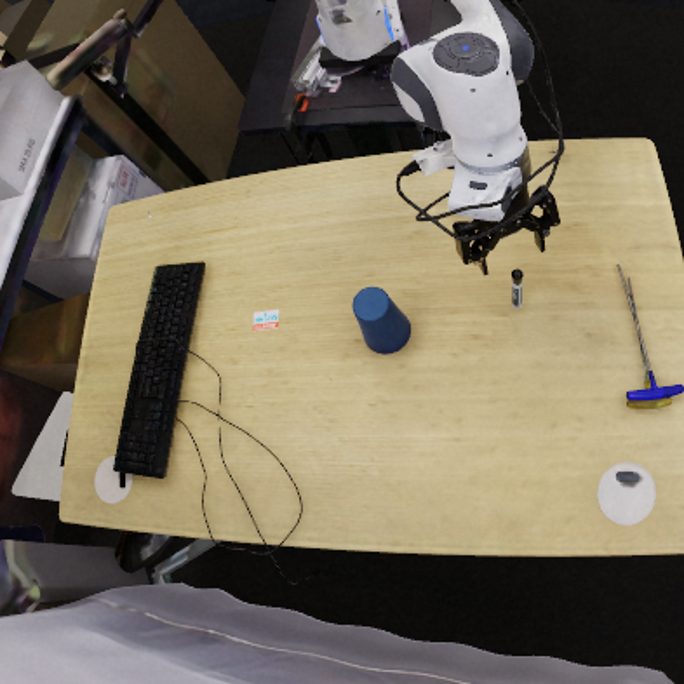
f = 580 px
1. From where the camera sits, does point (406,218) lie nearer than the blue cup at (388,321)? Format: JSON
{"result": false}
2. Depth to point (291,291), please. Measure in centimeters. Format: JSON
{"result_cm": 108.4}
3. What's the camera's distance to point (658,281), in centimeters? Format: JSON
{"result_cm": 89.6}
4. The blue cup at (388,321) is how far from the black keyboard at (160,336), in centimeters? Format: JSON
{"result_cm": 48.2}
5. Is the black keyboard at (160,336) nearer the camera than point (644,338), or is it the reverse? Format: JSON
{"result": "point (644,338)"}
